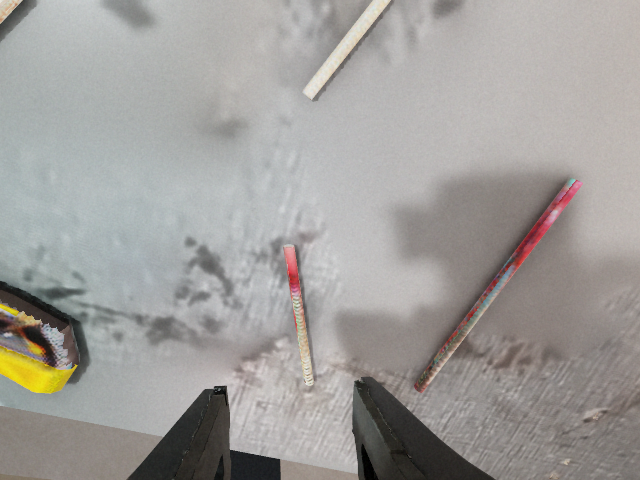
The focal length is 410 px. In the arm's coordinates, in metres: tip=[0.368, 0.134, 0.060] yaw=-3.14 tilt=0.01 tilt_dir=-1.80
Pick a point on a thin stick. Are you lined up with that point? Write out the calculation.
Thin stick: pixel (287, 248)
Where the gripper would land: (280, 237)
Gap right in the image ≈ 0.002 m
Gap up in the image ≈ -0.003 m
Image right, in the arm's axes = (cos(yaw), sin(yaw)) = (cos(-3.14), sin(-3.14)) = (-1.000, -0.002)
Image up, in the arm's axes = (-sin(yaw), cos(yaw)) = (0.002, -1.000)
Move = gap right × image right + gap up × image up = 0.002 × (-1.000, -0.002) + (-0.003) × (0.002, -1.000) = (-0.002, 0.003) m
Target = tip + move = (0.368, 0.134) + (-0.002, 0.003) = (0.366, 0.137) m
Length of the move = √((-0.002)² + 0.003²) = 0.004 m
Lined up (within 0.02 m)? 0.004 < 0.02, so yes
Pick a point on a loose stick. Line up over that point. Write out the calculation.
Loose stick: pixel (332, 60)
Where the gripper would land: (280, 237)
Gap right in the image ≈ 0.022 m
Gap up in the image ≈ 0.073 m
Image right, in the arm's axes = (cos(yaw), sin(yaw)) = (cos(-3.14), sin(-3.14)) = (-1.000, -0.002)
Image up, in the arm's axes = (-sin(yaw), cos(yaw)) = (0.002, -1.000)
Move = gap right × image right + gap up × image up = 0.022 × (-1.000, -0.002) + 0.073 × (0.002, -1.000) = (-0.022, -0.073) m
Target = tip + move = (0.368, 0.134) + (-0.022, -0.073) = (0.346, 0.061) m
Length of the move = √((-0.022)² + (-0.073)²) = 0.076 m
Already lined up (within 0.02 m)? 0.076 ≥ 0.02, so no
